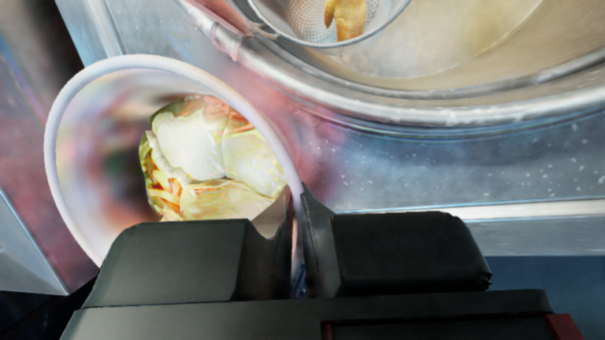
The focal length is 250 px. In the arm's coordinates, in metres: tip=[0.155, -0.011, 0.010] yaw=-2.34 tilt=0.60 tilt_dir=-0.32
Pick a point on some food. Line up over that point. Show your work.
Food: pixel (189, 118)
Going straight down, the gripper lands at: (318, 147)
Error right in the picture: about -0.071 m
Error up in the picture: about 0.033 m
Picture right, in the arm's axes = (cos(yaw), sin(yaw)) = (cos(-2.34), sin(-2.34)) = (-0.696, -0.718)
Picture up, in the arm's axes = (-sin(yaw), cos(yaw)) = (0.718, -0.696)
Move = error right * picture right + error up * picture up = -0.071 * (-0.696, -0.718) + 0.033 * (0.718, -0.696) = (0.073, 0.028) m
New position = tip + move = (0.155, -0.011) + (0.073, 0.028) = (0.228, 0.017) m
Distance to move = sqrt(0.073^2 + 0.028^2) = 0.078 m
Lined up to begin with (within 0.02 m)? 0.078 >= 0.02, so no
